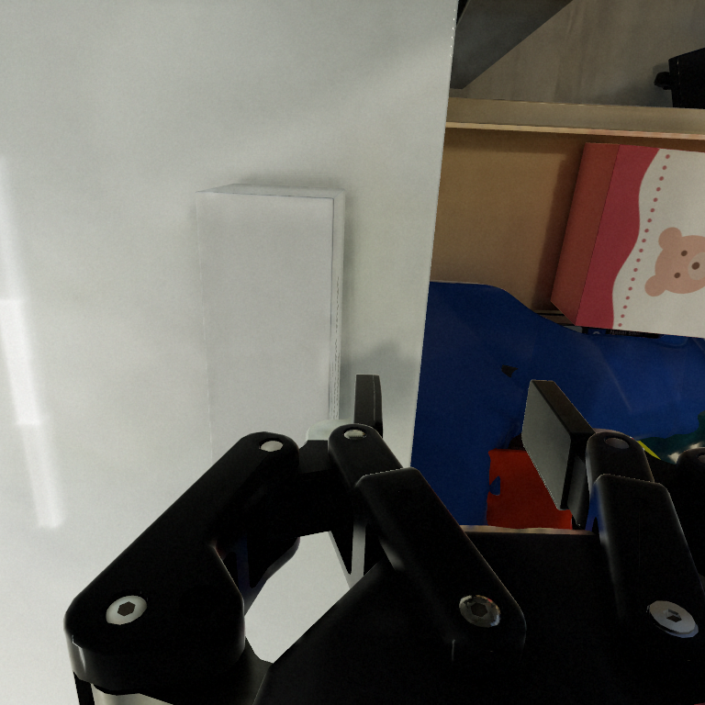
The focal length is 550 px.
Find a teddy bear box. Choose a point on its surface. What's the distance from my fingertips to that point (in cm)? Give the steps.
Where the fingertips would meet: pixel (449, 403), depth: about 17.3 cm
Teddy bear box: pixel (696, 226), depth: about 38.5 cm
Ahead = object depth - fingertip depth = 38.5 - 17.3 = 21.2 cm
Right of the fingertips: about 20.8 cm
Down from the fingertips: about -10.5 cm
Total distance = sqrt(ahead^2 + right^2 + down^2) = sqrt(21.2^2 + 20.8^2 + (-10.5)^2) = 31.5 cm
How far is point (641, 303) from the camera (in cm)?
40.7
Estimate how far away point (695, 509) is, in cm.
11.8
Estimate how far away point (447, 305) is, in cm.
43.1
